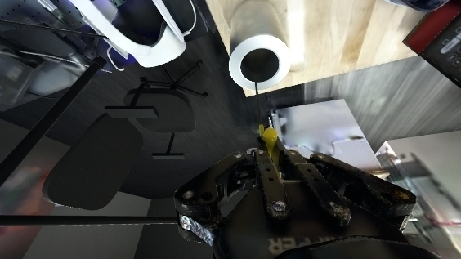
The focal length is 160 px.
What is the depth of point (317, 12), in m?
0.327
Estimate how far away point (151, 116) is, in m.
0.888
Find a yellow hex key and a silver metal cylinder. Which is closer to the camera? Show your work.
Yellow hex key: at (272, 132), depth ≈ 14.6 cm
Silver metal cylinder: at (267, 67), depth ≈ 29.5 cm
Compare the depths: 14.6 < 29.5
Closer: yellow hex key
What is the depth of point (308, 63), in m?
0.423
